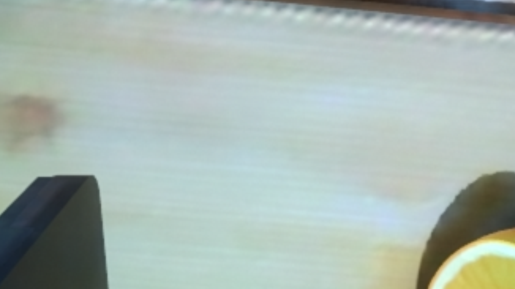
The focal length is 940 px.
Operator: Tell me the gap between the fingertips and the surface at (457, 136). In centimeters, please. Return JSON.
Robot: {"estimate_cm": 15.6}
Operator: Is the surface at (387, 220) beyond where the jaws end up after a 6 centimeters advance along their pointing direction? Return JSON.
Robot: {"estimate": true}
Operator: To line the hand up with the surface at (387, 220), how far left or right, and how far up or down? In centimeters, please. Return JSON. Positive means right and down.
Robot: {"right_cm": 0.5, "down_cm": 6.5}
